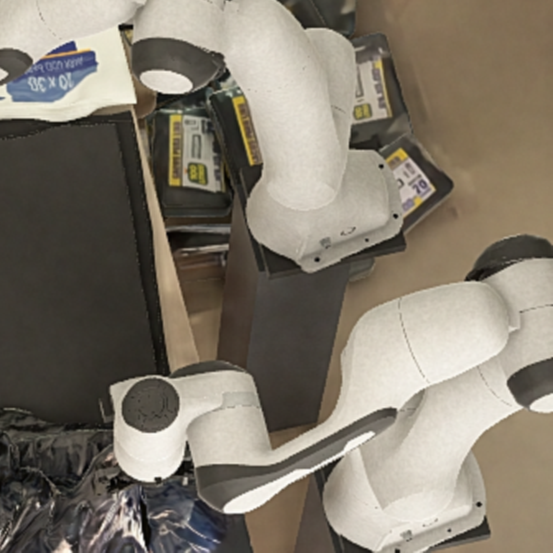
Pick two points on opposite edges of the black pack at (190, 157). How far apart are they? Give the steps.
Real size ≈ 18.7 cm
Endpoints: (188, 108), (193, 217)
Size in pixels = √((193 - 188)² + (217 - 108)²) = 109 px
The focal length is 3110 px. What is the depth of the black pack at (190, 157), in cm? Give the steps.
Distance = focal length · real size / size in pixels = 3110 · 18.7 / 109 = 533.6 cm
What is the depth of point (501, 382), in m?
3.833
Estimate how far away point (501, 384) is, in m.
3.834
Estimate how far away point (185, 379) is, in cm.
375.9
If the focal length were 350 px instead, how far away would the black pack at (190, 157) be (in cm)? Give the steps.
Distance = focal length · real size / size in pixels = 350 · 18.7 / 109 = 60.0 cm
